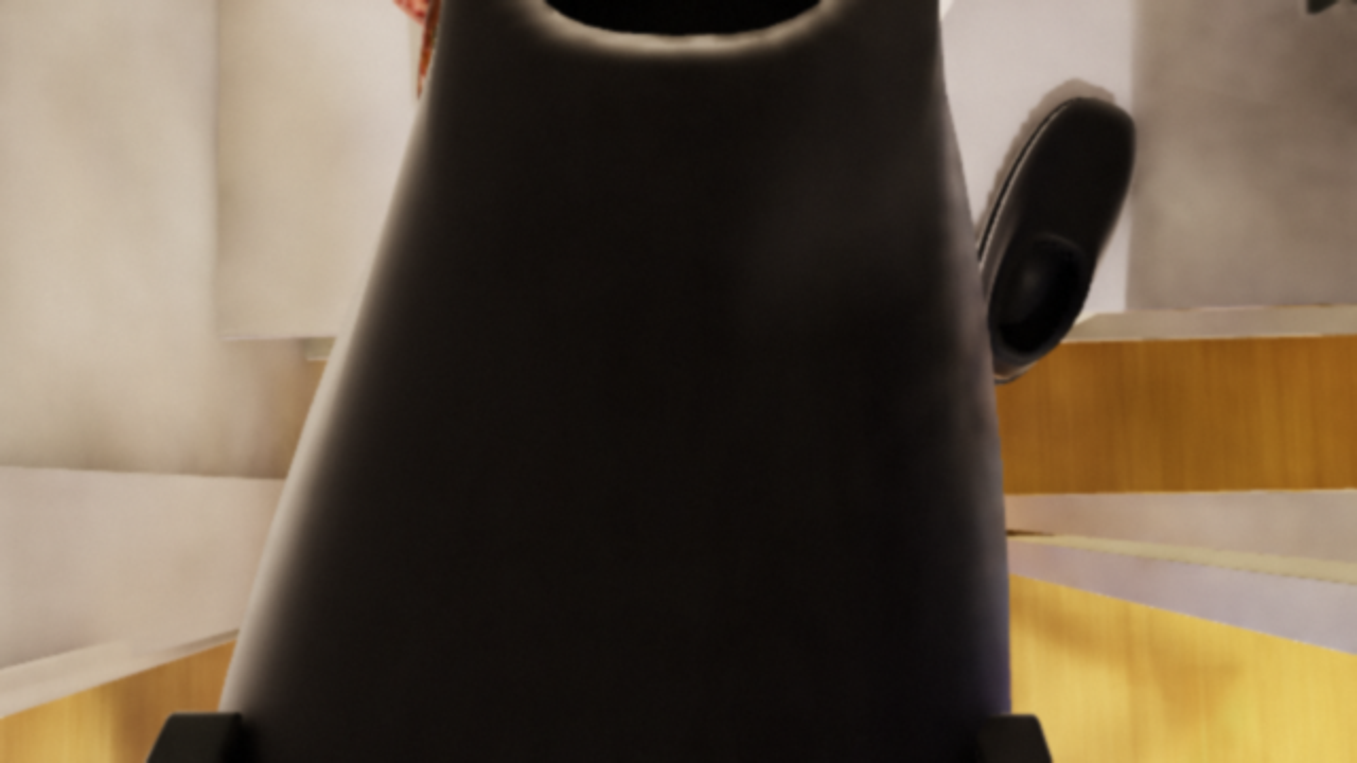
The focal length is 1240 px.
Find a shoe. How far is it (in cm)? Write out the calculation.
Position in the image: (1044, 185)
Opposite edges: (988, 215), (1102, 265)
Apparent size = √((1102 - 988)² + (265 - 215)²) = 124 px
True size ≈ 9.2 cm
Distance from the camera = focal length · true size / apparent size = 1240 · 9.2 / 124 = 92.0 cm
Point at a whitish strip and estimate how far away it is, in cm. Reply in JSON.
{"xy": [1201, 522], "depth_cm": 77.8}
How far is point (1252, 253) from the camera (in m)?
0.94
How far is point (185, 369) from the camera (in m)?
0.89
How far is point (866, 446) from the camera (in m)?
0.13
